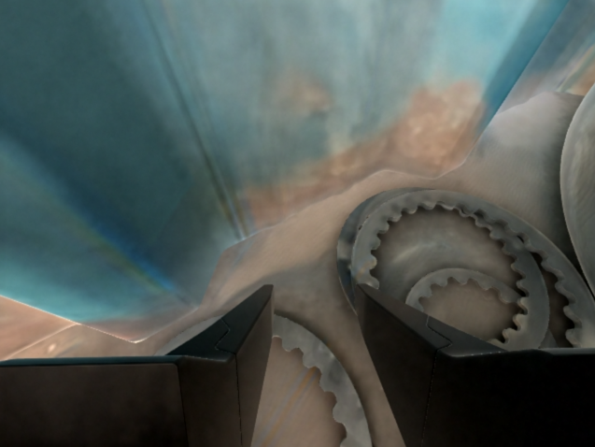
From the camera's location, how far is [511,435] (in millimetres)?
39

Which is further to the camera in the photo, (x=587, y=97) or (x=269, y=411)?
(x=587, y=97)

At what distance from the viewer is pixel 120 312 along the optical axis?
108 mm

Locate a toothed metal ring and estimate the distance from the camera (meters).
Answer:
(355, 436), 0.109 meters

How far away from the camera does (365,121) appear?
14.5cm

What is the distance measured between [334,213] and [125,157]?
12.6cm

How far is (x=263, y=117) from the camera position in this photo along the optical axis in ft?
0.353

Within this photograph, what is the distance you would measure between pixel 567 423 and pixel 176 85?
0.117m

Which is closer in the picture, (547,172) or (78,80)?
(78,80)

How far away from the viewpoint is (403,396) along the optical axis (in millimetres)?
70

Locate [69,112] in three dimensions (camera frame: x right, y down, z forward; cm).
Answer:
(-5.5, -2.7, 6.2)

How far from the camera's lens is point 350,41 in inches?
4.17

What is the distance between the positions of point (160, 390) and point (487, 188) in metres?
0.227

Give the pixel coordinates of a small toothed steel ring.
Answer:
(420, 284)

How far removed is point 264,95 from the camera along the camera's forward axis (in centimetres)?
10.1

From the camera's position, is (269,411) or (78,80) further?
(269,411)

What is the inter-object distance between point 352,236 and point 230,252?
0.257ft

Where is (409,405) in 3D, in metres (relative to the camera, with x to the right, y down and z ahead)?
(0.030, 0.048, 0.067)

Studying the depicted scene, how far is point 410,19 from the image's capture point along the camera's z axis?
11.3 centimetres
